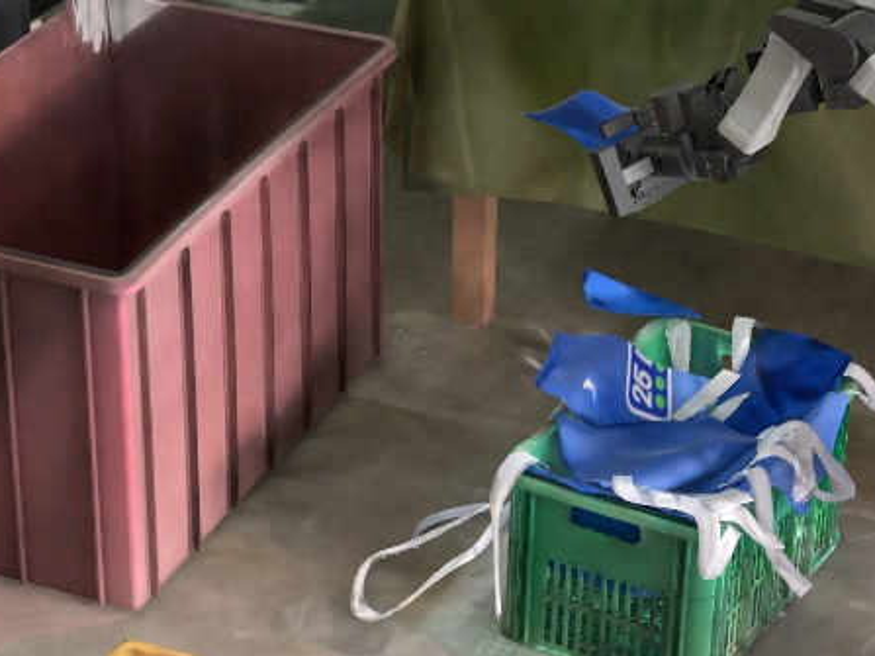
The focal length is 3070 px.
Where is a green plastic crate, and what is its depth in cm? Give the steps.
Position in the image: (662, 539)
Opposite edges: (507, 561), (769, 624)
Size in the image = √((769 − 507)² + (624 − 561)²) = 269 px
Actual size ≈ 39.1 cm
Distance = focal length × actual size ÷ size in the image = 3070 × 39.1 ÷ 269 = 446.2 cm
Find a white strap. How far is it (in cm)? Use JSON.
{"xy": [357, 609], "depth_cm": 430.1}
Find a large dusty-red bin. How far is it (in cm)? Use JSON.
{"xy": [89, 435], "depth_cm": 416.0}
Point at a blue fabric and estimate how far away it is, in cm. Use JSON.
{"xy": [830, 412], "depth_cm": 430.0}
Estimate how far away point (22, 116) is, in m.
4.670
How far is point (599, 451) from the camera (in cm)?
424.8
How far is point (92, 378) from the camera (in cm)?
412.3
